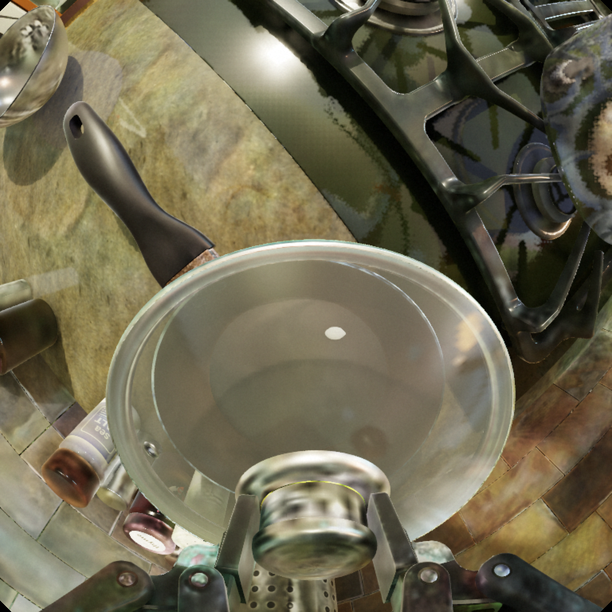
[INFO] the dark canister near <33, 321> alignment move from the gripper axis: Left 9.1 inches, up 2.4 inches.
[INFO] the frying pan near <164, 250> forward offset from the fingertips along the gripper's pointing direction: 2.5 inches.
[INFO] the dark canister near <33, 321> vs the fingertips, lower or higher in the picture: Higher.
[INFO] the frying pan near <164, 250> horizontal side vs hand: Left.
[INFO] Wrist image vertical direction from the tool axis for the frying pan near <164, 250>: Up.
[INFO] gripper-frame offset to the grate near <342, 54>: Right 0.8 inches, up 9.1 inches, forward 1.9 inches.
